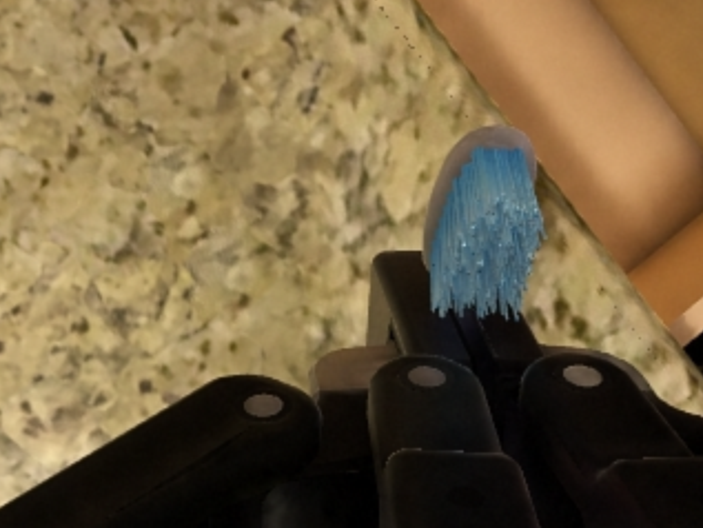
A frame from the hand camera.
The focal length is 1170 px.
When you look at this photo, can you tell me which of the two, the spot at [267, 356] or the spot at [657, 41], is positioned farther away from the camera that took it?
spot at [657, 41]
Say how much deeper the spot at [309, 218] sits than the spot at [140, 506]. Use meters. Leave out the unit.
0.238
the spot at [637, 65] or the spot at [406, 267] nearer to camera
spot at [406, 267]
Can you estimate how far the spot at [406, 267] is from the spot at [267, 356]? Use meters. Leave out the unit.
0.183
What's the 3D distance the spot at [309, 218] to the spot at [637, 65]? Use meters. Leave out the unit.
0.221
